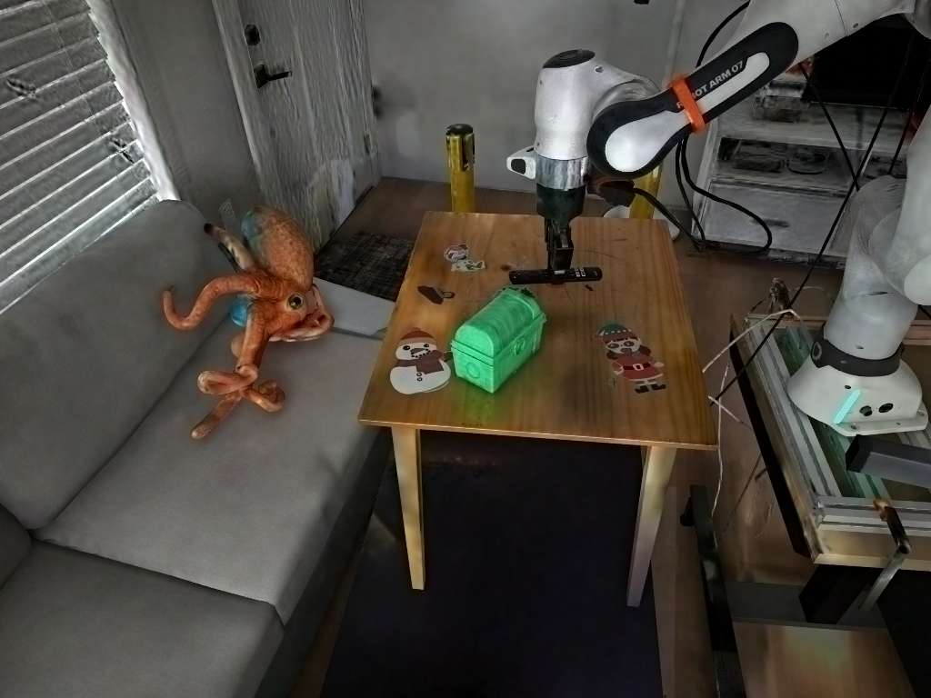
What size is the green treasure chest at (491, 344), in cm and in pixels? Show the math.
True size: about 15.9 cm
Opposite edges: (460, 376), (536, 301)
Size in the image = sqrt((536 - 460)^2 + (376 - 301)^2) = 107 px
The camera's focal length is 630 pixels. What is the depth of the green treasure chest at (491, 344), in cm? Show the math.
Distance from the camera = focal length * true size / size in the image = 630 * 15.9 / 107 = 93.6 cm
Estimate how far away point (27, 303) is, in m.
1.38
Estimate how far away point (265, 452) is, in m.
1.53
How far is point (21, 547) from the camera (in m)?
1.32
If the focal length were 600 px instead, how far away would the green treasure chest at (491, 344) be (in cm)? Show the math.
Distance from the camera = focal length * true size / size in the image = 600 * 15.9 / 107 = 89.2 cm
